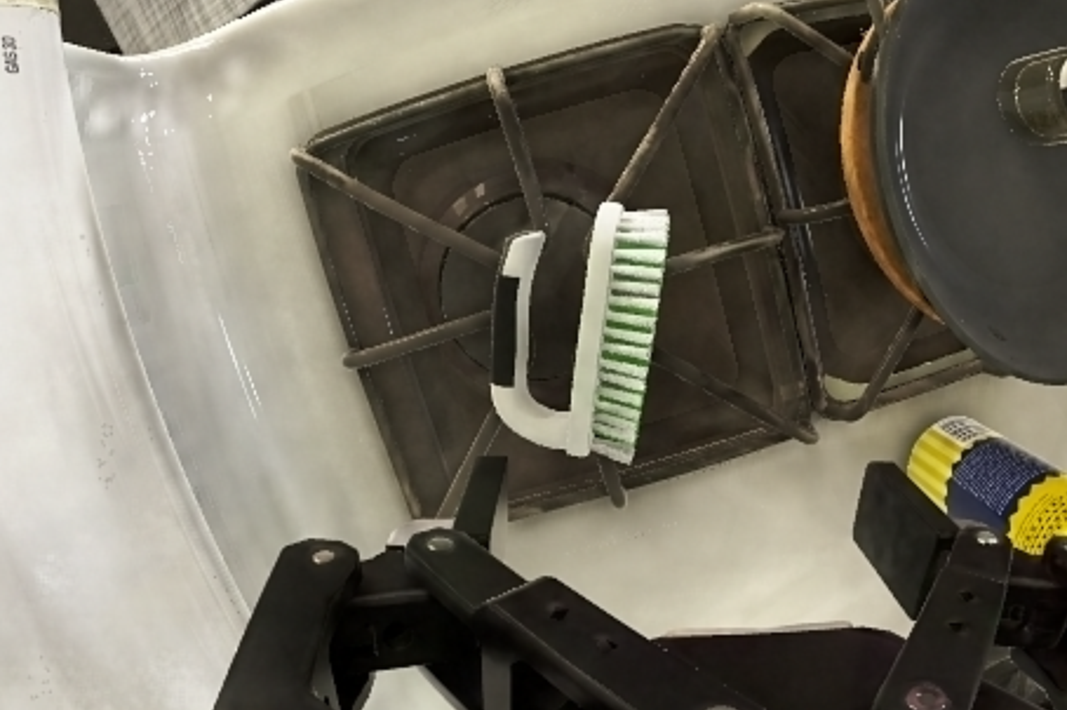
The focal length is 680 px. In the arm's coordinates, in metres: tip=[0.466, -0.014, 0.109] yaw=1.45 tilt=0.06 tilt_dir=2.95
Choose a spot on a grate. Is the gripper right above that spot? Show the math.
Grate: pixel (891, 358)
Spot straight below the gripper: (636, 382)
Offset right in the picture ≈ 0.127 m
Offset up in the picture ≈ 0.007 m
Picture right, in the arm's axes = (cos(yaw), sin(yaw)) = (cos(1.45), sin(1.45)) = (0.121, 0.993)
Picture up, in the arm's axes = (-sin(yaw), cos(yaw)) = (-0.993, 0.121)
Move = offset right · picture right + offset up · picture up = 0.127 · (0.121, 0.993) + 0.007 · (-0.993, 0.121) = (0.008, 0.127) m
Goal = tip + move = (0.466, -0.014) + (0.008, 0.127) = (0.474, 0.113) m
Length of the move = √(0.008² + 0.127²) = 0.127 m
Lined up (within 0.02 m)? 0.127 ≥ 0.02, so no
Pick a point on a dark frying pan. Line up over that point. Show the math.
Dark frying pan: pixel (1051, 233)
Spot straight below the gripper: (636, 382)
Offset right in the picture ≈ 0.205 m
Offset up in the picture ≈ 0.076 m
Picture right, in the arm's axes = (cos(yaw), sin(yaw)) = (cos(1.45), sin(1.45)) = (0.121, 0.993)
Picture up, in the arm's axes = (-sin(yaw), cos(yaw)) = (-0.993, 0.121)
Move = offset right · picture right + offset up · picture up = 0.205 · (0.121, 0.993) + 0.076 · (-0.993, 0.121) = (-0.051, 0.213) m
Goal = tip + move = (0.466, -0.014) + (-0.051, 0.213) = (0.415, 0.199) m
Length of the move = √((-0.051)² + 0.213²) = 0.219 m
Lined up before moving (within 0.02 m)? 0.219 ≥ 0.02, so no
